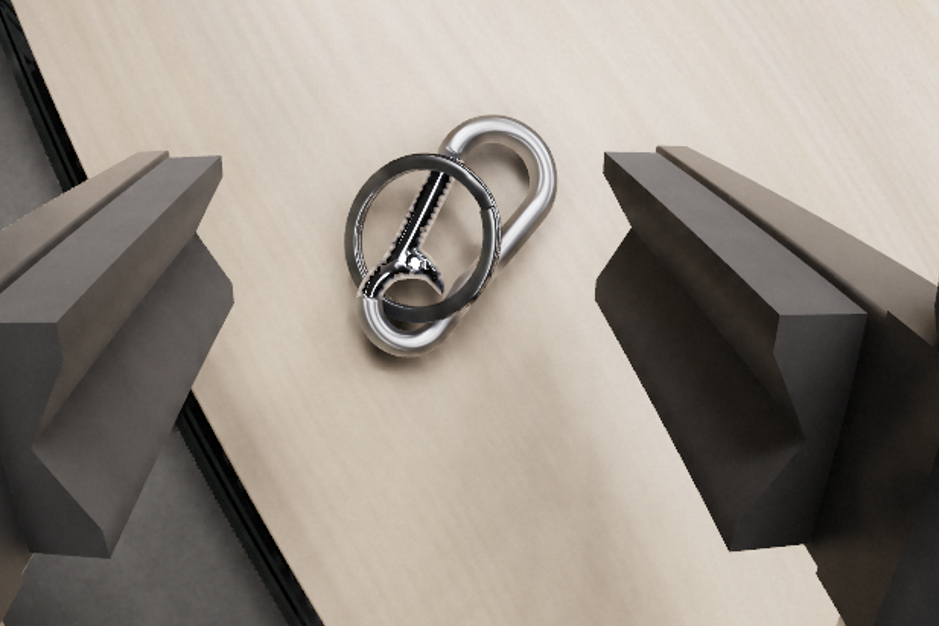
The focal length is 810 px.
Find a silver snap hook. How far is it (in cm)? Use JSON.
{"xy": [509, 131], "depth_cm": 14.4}
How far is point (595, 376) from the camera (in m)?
0.145
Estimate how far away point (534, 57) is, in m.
0.156
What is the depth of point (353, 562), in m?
0.141
